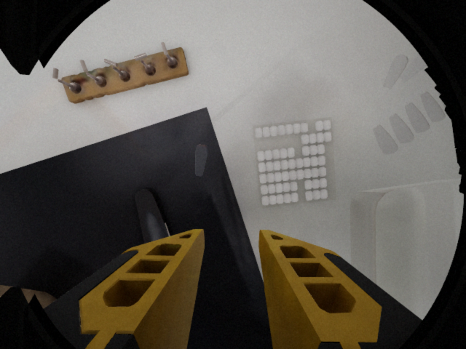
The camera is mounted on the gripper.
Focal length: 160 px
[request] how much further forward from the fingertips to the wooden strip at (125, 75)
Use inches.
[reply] About 3.8 in, forward only.
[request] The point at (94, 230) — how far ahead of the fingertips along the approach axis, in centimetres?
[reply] 5.8 cm.
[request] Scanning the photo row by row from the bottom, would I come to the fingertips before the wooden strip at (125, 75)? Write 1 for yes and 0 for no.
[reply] 1.
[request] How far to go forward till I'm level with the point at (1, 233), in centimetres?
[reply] Close to 5.5 cm.
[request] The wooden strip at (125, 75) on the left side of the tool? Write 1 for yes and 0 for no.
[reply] 1
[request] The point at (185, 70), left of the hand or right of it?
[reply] Left, no doubt.
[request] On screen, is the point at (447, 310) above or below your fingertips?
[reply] The point at (447, 310) appears below the fingertips in the picture.
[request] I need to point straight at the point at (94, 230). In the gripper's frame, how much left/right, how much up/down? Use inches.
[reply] Move the gripper 5.6 in left and 1.9 in down.
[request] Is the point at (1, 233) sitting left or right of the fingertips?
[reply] From what I can see, left.
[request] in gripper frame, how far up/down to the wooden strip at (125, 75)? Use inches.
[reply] Go 3.7 in up.
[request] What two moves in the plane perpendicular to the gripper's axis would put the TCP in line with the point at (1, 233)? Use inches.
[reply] To center the point at (1, 233) on the tool axis, the gripper moves 9.3 in left and 2.0 in down.
